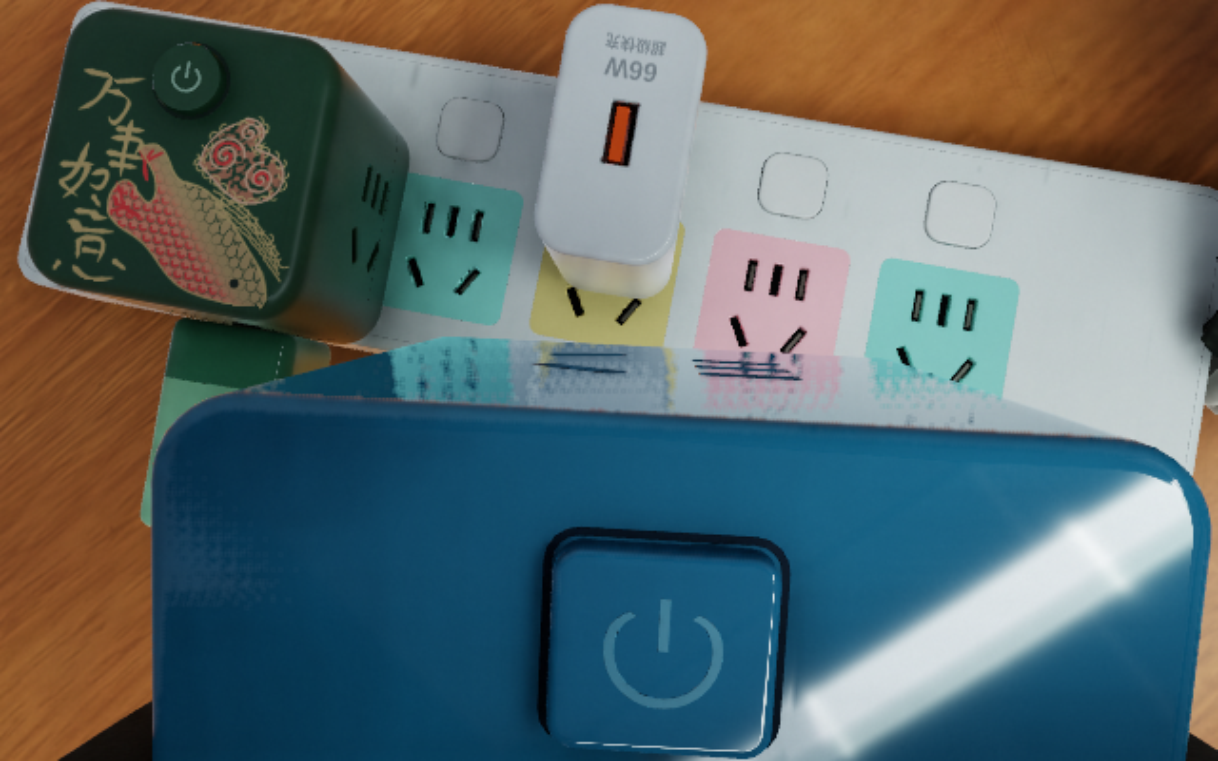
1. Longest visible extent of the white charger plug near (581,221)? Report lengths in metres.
Approx. 0.06 m.
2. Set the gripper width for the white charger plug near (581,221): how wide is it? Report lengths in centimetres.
Approx. 3 cm.
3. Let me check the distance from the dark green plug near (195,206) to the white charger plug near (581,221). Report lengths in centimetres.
Approx. 8 cm.
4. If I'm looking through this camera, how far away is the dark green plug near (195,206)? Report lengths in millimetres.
Approx. 184 mm.
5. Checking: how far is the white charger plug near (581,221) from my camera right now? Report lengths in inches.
Approx. 7 in.
